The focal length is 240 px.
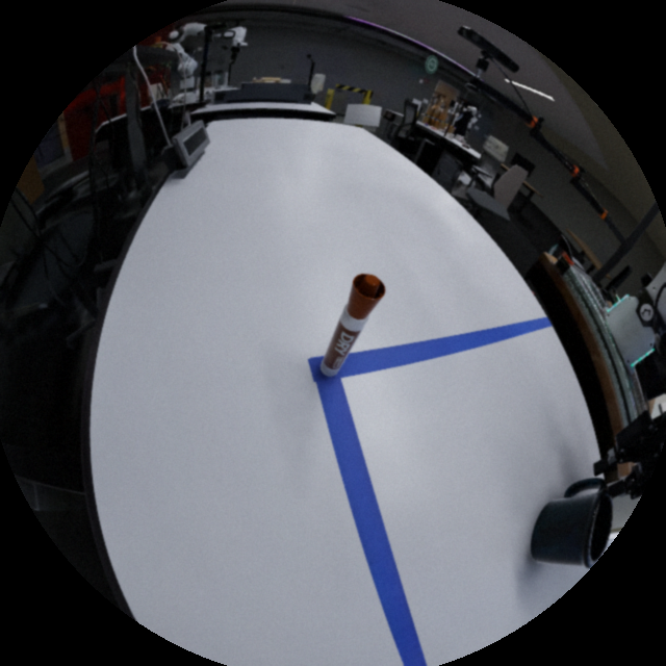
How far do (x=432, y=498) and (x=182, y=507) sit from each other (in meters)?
0.220

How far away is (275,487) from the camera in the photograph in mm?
161

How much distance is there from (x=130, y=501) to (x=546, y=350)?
62.0 centimetres

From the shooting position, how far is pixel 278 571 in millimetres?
121

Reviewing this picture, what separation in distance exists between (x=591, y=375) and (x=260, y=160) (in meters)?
0.944

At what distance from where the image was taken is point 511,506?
17.4 cm

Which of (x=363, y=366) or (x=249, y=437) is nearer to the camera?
(x=249, y=437)

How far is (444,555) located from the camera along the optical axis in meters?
0.143

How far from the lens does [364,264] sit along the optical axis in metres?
0.314

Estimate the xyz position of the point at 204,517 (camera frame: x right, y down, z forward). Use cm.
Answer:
(-10.3, 14.8, 13.3)

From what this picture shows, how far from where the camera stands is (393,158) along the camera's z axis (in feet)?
2.193

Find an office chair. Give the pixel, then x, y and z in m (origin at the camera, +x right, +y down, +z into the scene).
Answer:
(479,203), at (1.165, -1.033, 1.478)

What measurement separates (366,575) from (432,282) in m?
0.364

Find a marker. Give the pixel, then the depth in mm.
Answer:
[338,348], 175 mm

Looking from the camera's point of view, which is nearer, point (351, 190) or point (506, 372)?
point (506, 372)

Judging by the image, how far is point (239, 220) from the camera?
0.317m

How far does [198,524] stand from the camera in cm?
12.8

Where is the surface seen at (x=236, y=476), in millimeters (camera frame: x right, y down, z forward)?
(-77, 115, 159)

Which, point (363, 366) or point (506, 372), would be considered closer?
point (363, 366)
